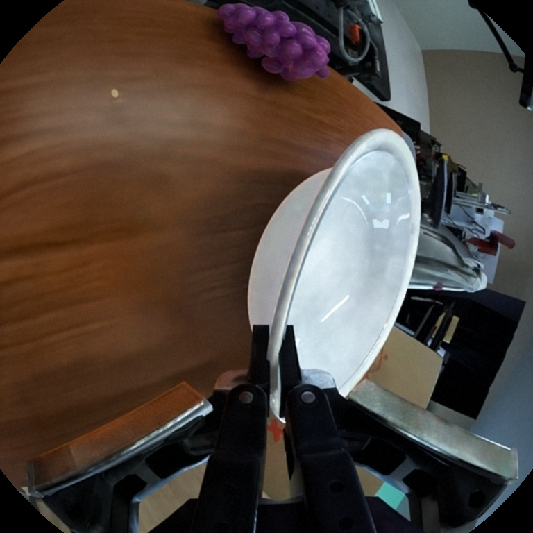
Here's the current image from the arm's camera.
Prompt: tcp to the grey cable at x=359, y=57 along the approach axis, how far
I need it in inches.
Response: About 7.8in.

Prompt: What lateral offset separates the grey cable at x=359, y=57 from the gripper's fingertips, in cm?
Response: Right: 12.2cm.

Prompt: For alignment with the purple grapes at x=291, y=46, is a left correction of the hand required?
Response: No.

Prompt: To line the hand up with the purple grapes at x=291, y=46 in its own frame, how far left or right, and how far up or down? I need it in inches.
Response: Right: 0.4in, up: 6.0in.

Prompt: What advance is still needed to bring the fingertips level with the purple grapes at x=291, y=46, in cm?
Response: About 3.6cm.

